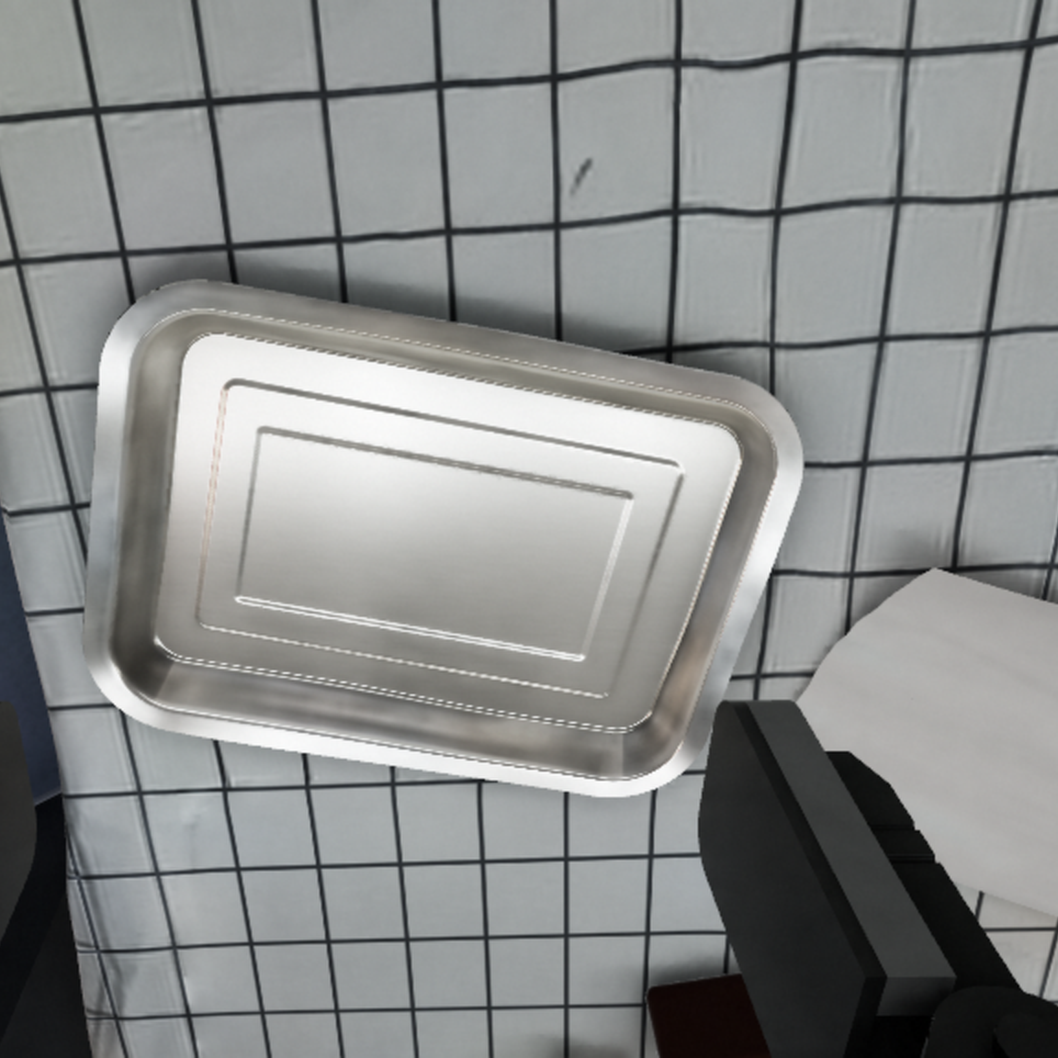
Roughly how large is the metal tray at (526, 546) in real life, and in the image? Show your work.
Actual size ~ 25.5 cm
Edge pixels: (91, 488), (758, 603)
Size in the image = sqrt((758 - 91)**2 + (603 - 488)**2) = 677 px
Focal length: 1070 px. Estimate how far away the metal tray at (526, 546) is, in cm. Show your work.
Distance = focal length * actual size / size in the image = 1070 * 25.5 / 677 = 40.3 cm
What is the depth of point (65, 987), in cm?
70.1
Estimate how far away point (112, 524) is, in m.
0.404
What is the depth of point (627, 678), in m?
0.447
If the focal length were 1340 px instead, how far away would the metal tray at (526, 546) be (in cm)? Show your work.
Distance = focal length * actual size / size in the image = 1340 * 25.5 / 677 = 50.5 cm
